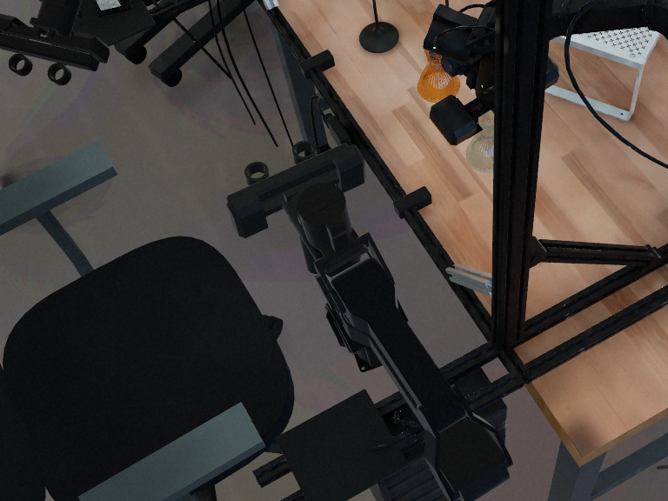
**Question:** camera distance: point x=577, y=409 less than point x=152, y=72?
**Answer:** yes

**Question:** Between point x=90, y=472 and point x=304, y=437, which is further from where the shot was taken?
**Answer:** point x=90, y=472

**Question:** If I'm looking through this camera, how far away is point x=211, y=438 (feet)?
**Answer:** 4 feet

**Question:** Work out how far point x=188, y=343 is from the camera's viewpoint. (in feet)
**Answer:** 5 feet

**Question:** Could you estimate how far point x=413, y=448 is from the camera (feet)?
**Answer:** 4 feet

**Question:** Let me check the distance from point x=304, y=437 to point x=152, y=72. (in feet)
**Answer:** 5 feet

